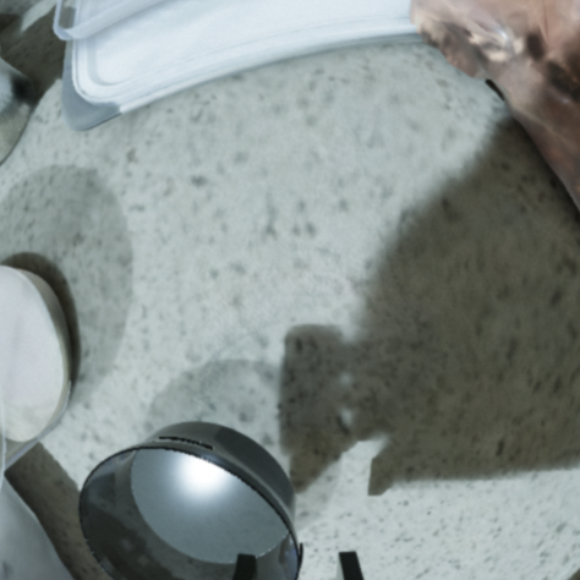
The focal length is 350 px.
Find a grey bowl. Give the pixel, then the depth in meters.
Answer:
(224, 505), 0.158 meters

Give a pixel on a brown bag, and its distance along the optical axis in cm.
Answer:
[575,43], 9.6 cm

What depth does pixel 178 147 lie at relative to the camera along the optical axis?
0.166 m

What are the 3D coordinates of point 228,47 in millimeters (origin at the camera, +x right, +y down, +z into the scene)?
(-33, -132, 158)

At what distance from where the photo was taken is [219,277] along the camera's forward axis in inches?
6.40

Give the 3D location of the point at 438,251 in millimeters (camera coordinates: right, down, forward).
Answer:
(70, -19, 156)

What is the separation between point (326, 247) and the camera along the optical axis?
15.9cm

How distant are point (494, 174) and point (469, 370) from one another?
0.330ft

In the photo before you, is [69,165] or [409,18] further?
[69,165]

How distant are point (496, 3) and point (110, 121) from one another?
0.205 meters

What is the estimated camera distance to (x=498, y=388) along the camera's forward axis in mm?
151

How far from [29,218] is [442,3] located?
0.825 ft

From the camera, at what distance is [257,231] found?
162 millimetres

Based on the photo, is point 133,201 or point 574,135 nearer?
point 574,135

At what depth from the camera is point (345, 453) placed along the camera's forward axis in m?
0.156

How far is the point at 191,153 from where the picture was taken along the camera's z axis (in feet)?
0.544

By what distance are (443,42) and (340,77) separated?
0.062 meters

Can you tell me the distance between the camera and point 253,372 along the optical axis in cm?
16.0
